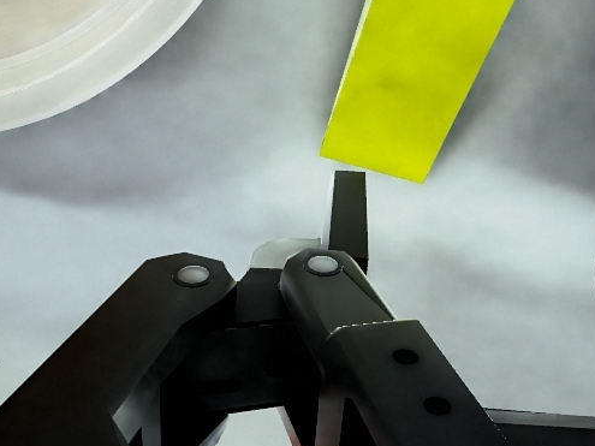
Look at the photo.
The camera depth at the point at (149, 414) is 10.2 centimeters.
From the viewpoint of this photo, the yellow block at pixel (414, 79) is 20.1 centimeters away.
The distance from the camera to the point at (268, 155) comes out to 22.7 centimeters.
The camera is separated from the point at (71, 112) by 22.5 centimeters.
The distance from the camera to the point at (81, 13) is 17.5 centimeters.
